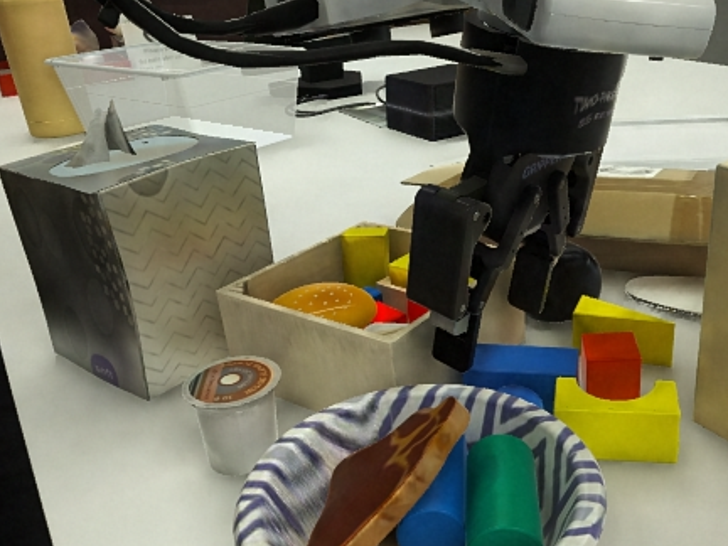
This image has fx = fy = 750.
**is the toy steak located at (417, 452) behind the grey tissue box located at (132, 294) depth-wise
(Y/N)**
N

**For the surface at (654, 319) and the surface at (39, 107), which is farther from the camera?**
surface at (39, 107)

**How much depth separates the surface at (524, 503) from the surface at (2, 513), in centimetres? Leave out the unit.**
129.3

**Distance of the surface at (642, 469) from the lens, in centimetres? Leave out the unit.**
35.3

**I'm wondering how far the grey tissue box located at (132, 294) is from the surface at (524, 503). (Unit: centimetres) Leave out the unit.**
25.5

